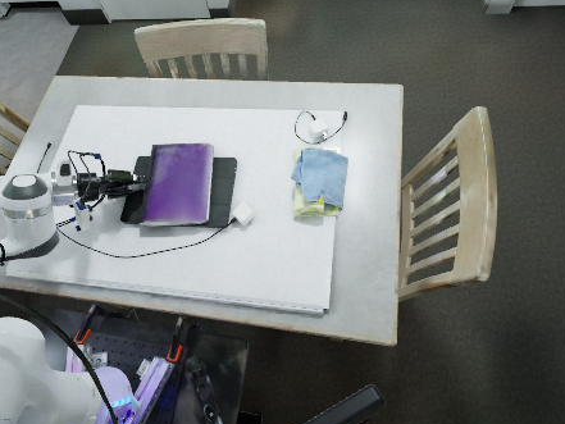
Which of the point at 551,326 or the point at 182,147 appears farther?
the point at 551,326

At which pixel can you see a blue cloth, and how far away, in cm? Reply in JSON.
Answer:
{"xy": [329, 183], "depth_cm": 99.0}

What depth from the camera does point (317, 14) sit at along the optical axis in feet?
7.922

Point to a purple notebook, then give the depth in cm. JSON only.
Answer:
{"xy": [182, 195], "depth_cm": 101.8}

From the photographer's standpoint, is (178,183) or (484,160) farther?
(178,183)

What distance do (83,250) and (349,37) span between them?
1.980 metres

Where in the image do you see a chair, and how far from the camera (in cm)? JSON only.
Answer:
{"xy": [481, 237], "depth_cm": 80.1}

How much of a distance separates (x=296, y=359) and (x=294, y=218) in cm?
82.2

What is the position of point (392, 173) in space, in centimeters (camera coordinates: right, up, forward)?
(29.7, 10.4, 102.9)

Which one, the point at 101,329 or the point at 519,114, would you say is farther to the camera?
the point at 519,114

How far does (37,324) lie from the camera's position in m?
0.966

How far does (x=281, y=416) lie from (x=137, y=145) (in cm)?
115.8

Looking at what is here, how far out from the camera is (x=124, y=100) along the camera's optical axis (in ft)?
4.072

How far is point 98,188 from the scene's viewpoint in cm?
94.3

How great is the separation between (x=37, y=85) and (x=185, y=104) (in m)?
1.836

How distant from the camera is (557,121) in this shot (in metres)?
1.919

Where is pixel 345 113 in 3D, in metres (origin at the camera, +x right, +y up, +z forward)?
(0.183, 0.289, 1.112)

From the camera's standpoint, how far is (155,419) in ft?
2.736

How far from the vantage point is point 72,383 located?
2.137 feet

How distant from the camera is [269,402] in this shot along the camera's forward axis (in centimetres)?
149.7
